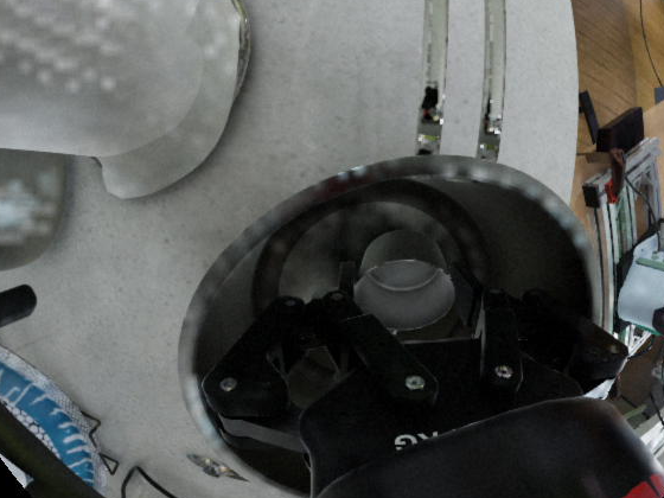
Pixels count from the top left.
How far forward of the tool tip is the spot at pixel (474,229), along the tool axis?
0.016 meters.

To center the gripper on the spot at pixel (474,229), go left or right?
Right.

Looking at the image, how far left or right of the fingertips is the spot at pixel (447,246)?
0.034 meters right.

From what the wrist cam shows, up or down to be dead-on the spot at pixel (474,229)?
Up.

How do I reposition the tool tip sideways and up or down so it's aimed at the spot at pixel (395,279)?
0.001 meters left, 0.008 meters down.

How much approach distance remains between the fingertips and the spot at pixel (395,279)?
0.011 meters.

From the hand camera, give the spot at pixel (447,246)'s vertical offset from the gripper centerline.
0.010 meters up.

